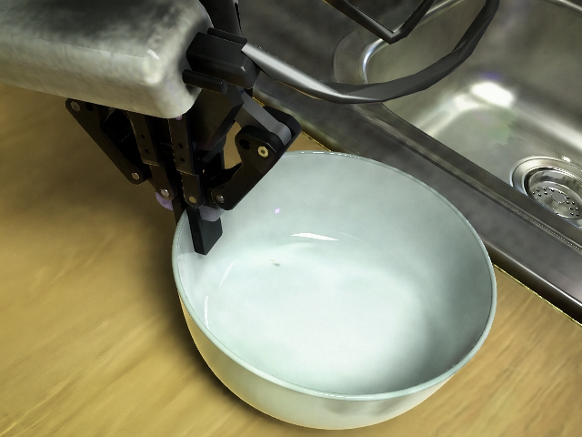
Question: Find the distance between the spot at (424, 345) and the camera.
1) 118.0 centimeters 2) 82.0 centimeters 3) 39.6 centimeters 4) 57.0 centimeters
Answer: 3

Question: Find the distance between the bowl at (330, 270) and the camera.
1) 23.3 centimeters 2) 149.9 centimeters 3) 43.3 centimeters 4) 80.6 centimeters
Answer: 3

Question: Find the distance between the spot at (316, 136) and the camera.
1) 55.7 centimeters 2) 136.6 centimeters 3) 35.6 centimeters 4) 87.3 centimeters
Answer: 1

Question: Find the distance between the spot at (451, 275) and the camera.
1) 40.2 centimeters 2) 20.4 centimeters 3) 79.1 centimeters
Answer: 1

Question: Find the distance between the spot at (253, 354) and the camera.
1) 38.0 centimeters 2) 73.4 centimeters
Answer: 1

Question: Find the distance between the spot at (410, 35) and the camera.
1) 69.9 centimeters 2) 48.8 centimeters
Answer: 1

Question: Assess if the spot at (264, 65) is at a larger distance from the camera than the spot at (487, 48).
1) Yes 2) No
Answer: 2

